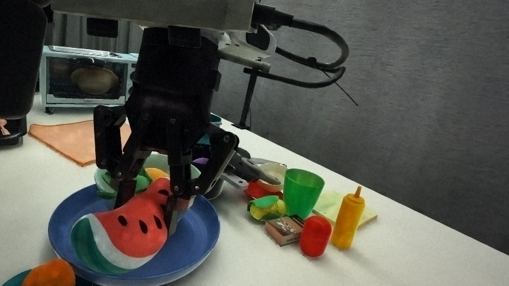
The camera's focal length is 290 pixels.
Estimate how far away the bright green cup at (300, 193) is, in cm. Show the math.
Actual span ≈ 6.7 cm
Endpoints: (283, 189), (318, 198)
Apparent span = √((318 - 283)² + (198 - 189)²) = 36 px
Distance from the camera = focal length × actual span / apparent span = 290 × 6.7 / 36 = 54.0 cm
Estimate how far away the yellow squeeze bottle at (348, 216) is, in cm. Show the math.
Actual span ≈ 11.6 cm
Endpoints: (338, 248), (359, 185)
Apparent span = √((359 - 338)² + (248 - 185)²) = 66 px
Distance from the camera = focal length × actual span / apparent span = 290 × 11.6 / 66 = 51.0 cm
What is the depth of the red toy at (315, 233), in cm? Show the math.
Actual span ≈ 6.7 cm
Endpoints: (310, 257), (320, 215)
Apparent span = √((320 - 310)² + (257 - 215)²) = 43 px
Distance from the camera = focal length × actual span / apparent span = 290 × 6.7 / 43 = 45.2 cm
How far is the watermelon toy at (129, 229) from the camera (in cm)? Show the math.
Actual span ≈ 4.6 cm
Endpoints: (118, 207), (145, 262)
Apparent span = √((145 - 118)² + (262 - 207)²) = 61 px
Distance from the camera = focal length × actual span / apparent span = 290 × 4.6 / 61 = 21.9 cm
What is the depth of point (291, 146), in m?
1.257
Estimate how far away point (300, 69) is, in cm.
120.0
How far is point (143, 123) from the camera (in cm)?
25.9
